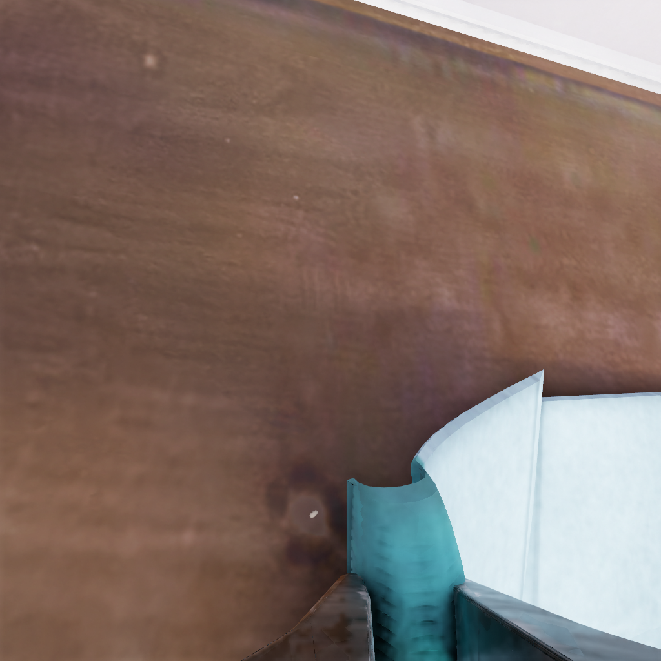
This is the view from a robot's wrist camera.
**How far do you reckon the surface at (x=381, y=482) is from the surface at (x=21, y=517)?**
As the crow flies, the surface at (x=381, y=482) to the surface at (x=21, y=517) is 8.5 cm.

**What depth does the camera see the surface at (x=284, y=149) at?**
The surface at (x=284, y=149) is at a depth of 16.3 cm.

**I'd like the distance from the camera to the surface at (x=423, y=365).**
Along the camera's viewing axis, the surface at (x=423, y=365) is 15.4 cm out.

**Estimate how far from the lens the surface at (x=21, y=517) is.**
From the lens, the surface at (x=21, y=517) is about 11.5 cm away.

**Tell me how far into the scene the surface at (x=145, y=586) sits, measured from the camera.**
Measured from the camera, the surface at (x=145, y=586) is 11.8 cm away.

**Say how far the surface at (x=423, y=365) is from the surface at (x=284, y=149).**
distance from the surface at (x=423, y=365) to the surface at (x=284, y=149) is roughly 7.9 cm

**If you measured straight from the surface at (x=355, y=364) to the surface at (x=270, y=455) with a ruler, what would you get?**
The surface at (x=355, y=364) and the surface at (x=270, y=455) sit about 3.5 cm from each other.

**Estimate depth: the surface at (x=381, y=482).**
From the lens, the surface at (x=381, y=482) is about 14.0 cm away.

